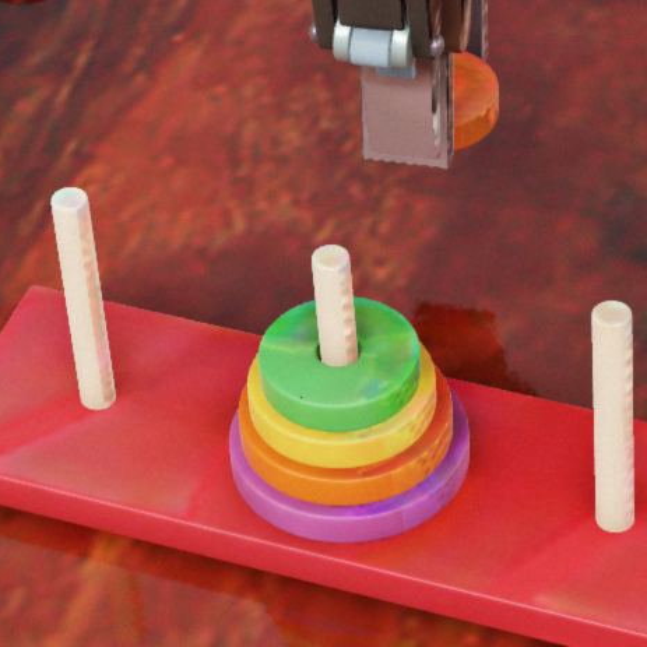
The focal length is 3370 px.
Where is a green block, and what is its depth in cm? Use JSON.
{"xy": [292, 371], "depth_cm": 70.6}
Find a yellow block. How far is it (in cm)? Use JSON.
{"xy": [313, 446], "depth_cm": 70.3}
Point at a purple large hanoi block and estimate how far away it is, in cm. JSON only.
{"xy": [284, 513], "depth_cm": 71.3}
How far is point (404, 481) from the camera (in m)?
0.71
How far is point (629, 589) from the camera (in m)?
0.70
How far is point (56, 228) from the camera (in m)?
0.72
